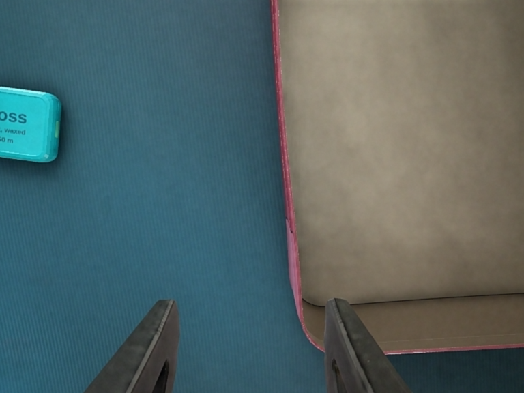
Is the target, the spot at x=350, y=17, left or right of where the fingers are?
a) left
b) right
b
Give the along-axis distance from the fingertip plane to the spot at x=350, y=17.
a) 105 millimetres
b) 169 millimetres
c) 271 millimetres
b
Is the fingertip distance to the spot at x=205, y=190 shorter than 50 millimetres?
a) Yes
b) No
b
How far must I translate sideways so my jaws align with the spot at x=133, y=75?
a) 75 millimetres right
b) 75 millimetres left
b
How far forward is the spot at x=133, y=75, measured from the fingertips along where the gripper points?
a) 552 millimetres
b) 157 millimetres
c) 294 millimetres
b
